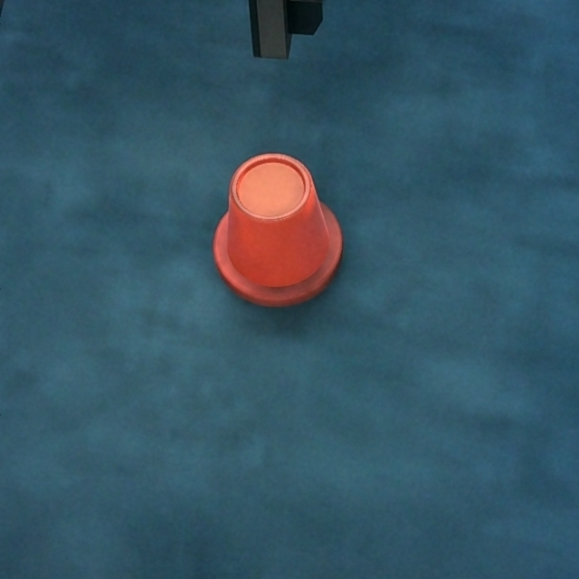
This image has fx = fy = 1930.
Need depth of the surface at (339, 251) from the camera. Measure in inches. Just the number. 19.3
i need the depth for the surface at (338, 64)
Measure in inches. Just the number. 20.7
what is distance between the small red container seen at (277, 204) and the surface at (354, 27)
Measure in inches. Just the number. 3.3
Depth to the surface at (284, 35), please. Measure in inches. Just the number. 14.8
